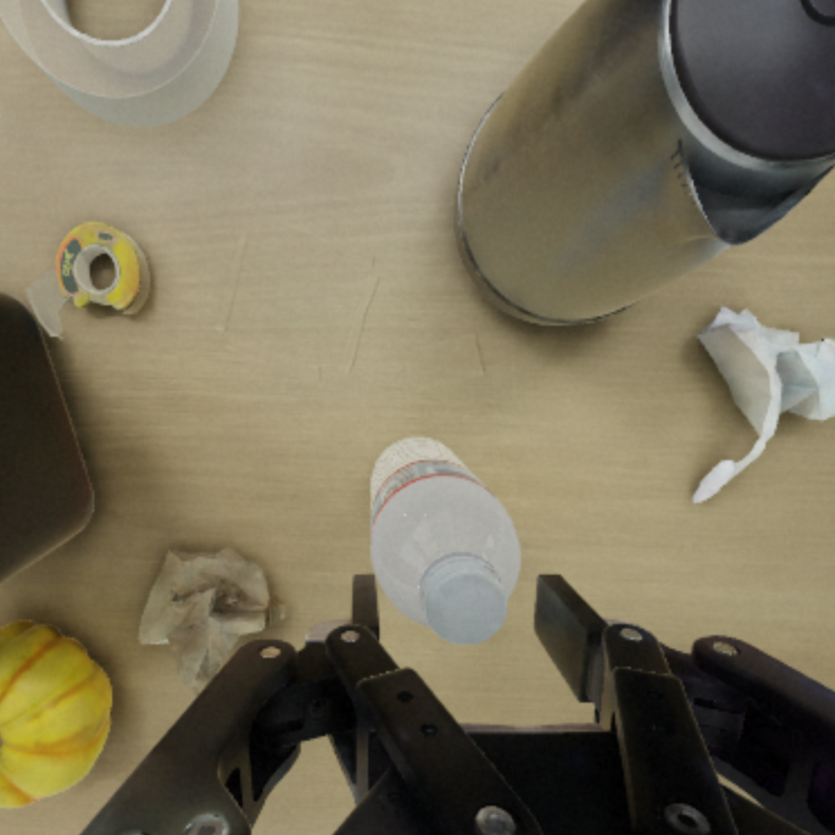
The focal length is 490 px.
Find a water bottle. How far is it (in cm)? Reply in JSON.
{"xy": [443, 501], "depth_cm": 18.7}
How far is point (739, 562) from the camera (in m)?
0.361
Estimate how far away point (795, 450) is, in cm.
34.3
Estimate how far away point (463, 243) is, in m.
0.286
